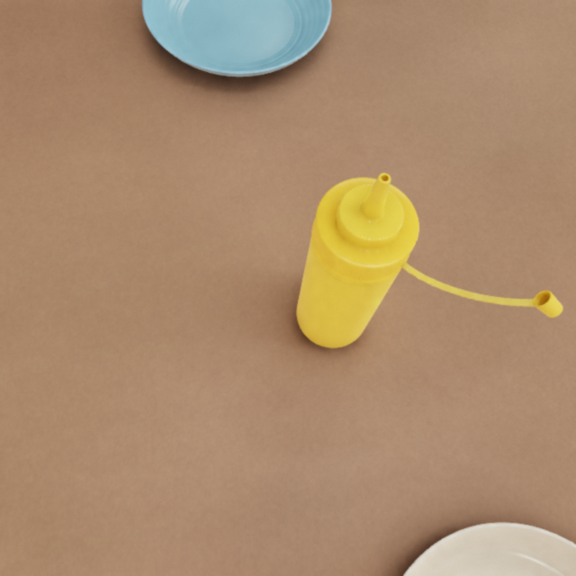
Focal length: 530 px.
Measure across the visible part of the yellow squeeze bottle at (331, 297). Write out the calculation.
Actual span: about 5.7 cm
Edge pixels: (301, 287), (374, 312)
Span in pixels = sqrt((374 - 301)^2 + (312 - 287)^2) = 77 px
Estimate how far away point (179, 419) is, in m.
0.421
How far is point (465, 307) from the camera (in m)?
0.472
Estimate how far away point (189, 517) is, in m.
0.394
